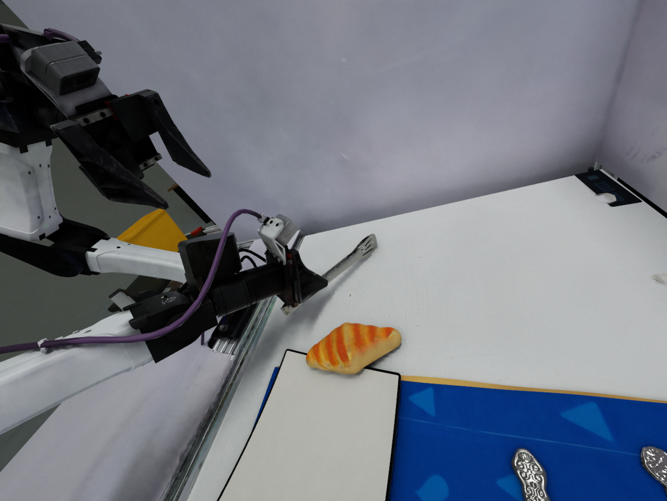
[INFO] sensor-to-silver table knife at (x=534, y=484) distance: 21.2 cm.
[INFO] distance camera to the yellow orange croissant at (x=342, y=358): 32.8 cm.
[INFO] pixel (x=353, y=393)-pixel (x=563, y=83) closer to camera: Pixel (x=353, y=393).
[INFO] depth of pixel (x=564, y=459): 21.8 cm.
